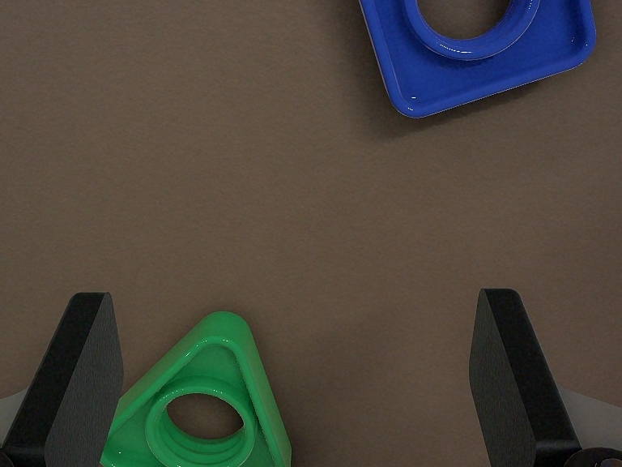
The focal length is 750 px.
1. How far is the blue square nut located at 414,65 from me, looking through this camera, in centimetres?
I'd say 15.8 centimetres.
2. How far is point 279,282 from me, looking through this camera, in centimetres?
I'd say 18.8 centimetres.
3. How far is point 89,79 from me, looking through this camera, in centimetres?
I'd say 17.1 centimetres.
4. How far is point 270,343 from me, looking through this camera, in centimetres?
I'd say 19.4 centimetres.
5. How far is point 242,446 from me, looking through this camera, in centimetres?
I'd say 19.0 centimetres.
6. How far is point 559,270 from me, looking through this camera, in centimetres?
I'd say 18.5 centimetres.
